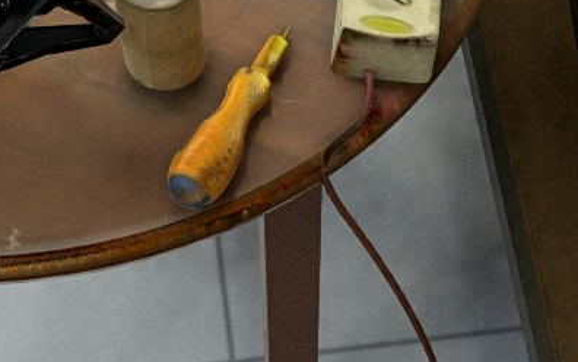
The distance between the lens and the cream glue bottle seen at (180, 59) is 0.85 meters.
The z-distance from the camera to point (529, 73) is 1.31 meters.
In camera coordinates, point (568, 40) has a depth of 1.33 meters.
